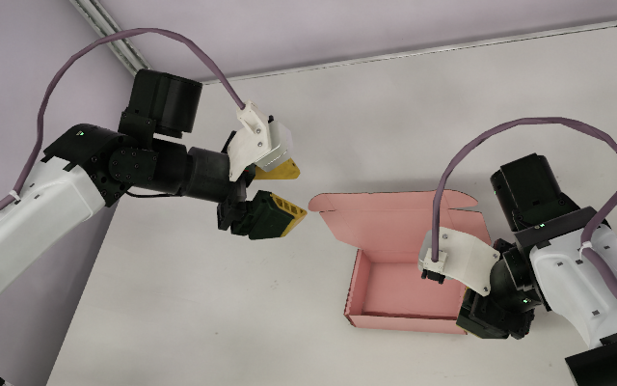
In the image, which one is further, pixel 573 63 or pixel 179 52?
pixel 179 52

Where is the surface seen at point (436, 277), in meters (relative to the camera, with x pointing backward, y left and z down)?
(-0.697, -0.132, 0.087)

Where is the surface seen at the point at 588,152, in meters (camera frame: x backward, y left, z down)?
(-0.924, -0.382, -0.055)

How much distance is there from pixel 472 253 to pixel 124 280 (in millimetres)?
647

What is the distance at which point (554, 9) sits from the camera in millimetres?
1073

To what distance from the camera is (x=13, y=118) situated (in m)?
1.100

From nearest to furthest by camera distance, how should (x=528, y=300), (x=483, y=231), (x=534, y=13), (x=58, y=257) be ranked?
(x=528, y=300)
(x=483, y=231)
(x=534, y=13)
(x=58, y=257)

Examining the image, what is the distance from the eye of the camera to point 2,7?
109.2cm

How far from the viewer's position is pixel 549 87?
101.1 cm

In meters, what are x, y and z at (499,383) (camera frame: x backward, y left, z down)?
(-0.799, -0.226, 0.225)

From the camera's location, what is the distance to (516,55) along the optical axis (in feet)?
3.512

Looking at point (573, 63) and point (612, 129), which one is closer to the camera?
point (612, 129)

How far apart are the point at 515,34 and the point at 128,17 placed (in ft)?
2.306

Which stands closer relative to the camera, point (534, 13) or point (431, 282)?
point (431, 282)

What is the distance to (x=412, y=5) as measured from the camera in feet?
3.679

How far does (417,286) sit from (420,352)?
0.093 metres

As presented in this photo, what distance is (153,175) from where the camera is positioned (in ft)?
2.364

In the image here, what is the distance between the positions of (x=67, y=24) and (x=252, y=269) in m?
0.576

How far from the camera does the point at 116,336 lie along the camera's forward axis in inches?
42.03

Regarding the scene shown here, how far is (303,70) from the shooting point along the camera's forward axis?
127.8cm

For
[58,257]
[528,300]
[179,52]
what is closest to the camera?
[528,300]

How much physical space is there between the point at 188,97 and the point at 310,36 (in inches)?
21.74

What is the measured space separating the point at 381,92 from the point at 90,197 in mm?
620
